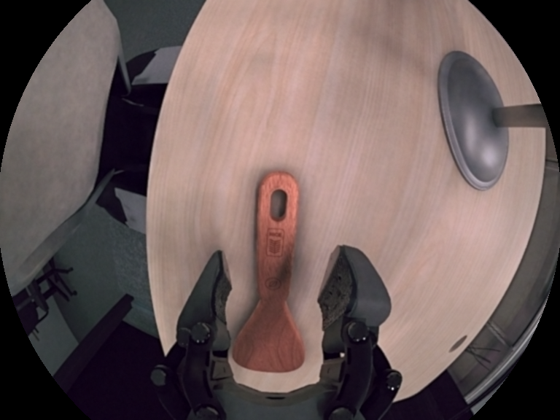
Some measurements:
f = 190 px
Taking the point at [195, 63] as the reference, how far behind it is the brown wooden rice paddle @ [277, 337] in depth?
roughly 2.0 inches

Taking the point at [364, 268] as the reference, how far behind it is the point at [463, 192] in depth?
roughly 2.2 inches

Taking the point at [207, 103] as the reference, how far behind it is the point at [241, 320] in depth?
roughly 1.8 inches

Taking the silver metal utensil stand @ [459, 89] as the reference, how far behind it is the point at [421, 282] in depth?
roughly 2.2 inches

